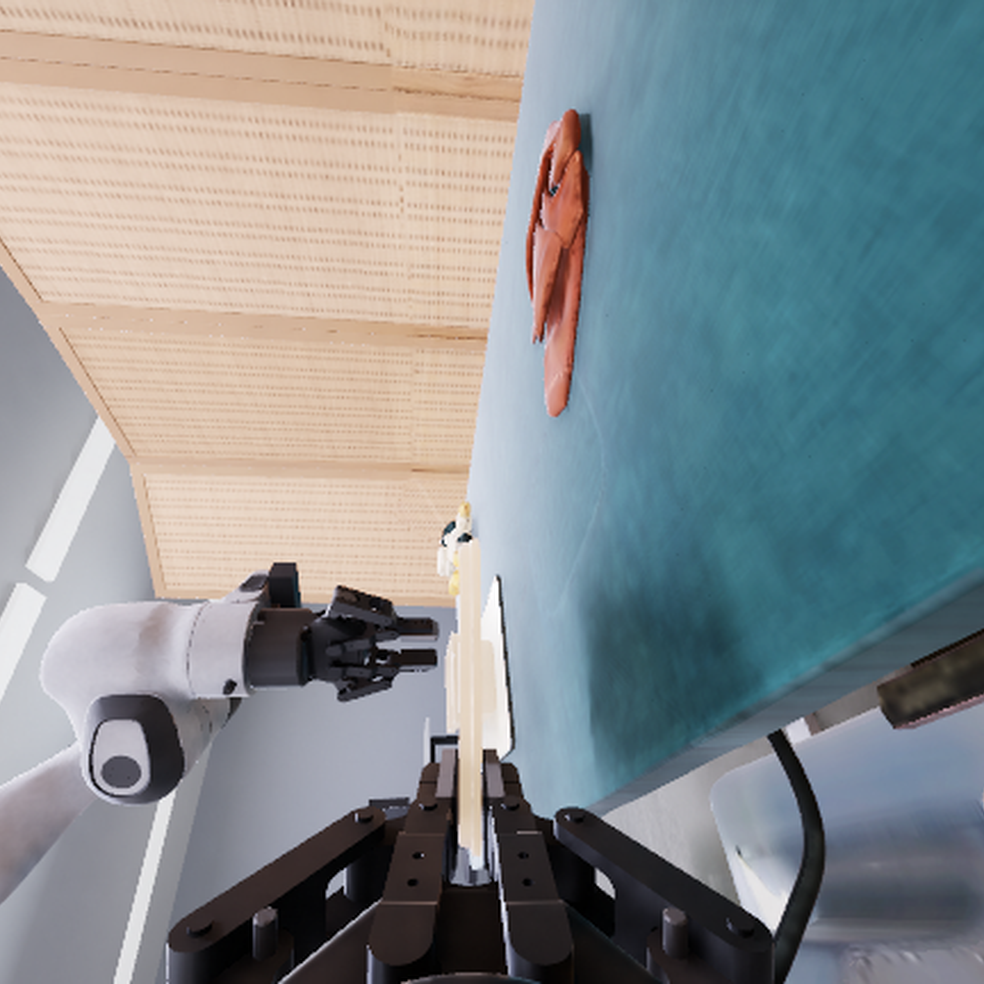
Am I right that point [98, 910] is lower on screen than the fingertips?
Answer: yes
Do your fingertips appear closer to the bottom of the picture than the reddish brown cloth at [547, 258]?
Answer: yes
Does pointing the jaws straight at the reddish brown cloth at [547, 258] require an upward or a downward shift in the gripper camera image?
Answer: up
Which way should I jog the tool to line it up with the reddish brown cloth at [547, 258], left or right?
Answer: right
